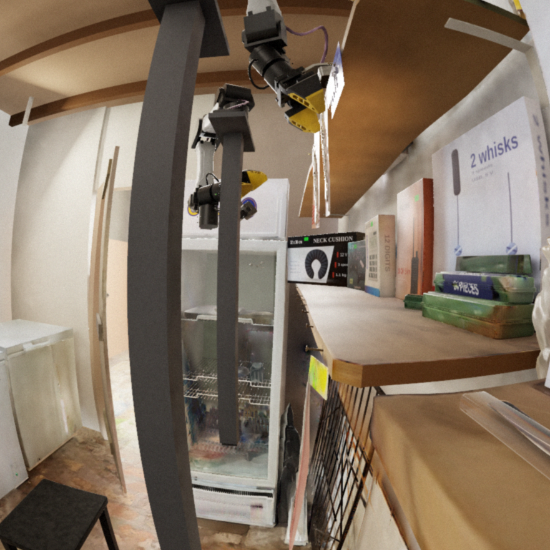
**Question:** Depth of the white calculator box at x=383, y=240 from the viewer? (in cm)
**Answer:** About 73.0 cm.

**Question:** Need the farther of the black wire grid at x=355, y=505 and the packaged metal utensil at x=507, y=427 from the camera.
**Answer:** The black wire grid.

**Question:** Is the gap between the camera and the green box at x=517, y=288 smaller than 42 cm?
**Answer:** Yes.

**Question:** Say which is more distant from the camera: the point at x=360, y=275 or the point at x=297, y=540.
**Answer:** The point at x=297, y=540.

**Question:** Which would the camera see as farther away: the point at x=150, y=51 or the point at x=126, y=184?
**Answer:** The point at x=126, y=184.

